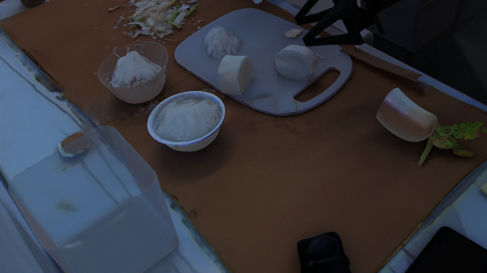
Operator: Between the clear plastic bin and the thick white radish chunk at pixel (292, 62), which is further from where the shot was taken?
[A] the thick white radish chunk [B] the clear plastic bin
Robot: [A] the thick white radish chunk
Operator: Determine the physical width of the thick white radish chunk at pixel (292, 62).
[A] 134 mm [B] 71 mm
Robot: [B] 71 mm
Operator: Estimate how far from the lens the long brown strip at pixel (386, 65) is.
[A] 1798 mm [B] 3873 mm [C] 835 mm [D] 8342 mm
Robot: [C] 835 mm
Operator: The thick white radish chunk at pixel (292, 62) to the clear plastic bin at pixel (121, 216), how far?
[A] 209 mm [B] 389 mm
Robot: [B] 389 mm
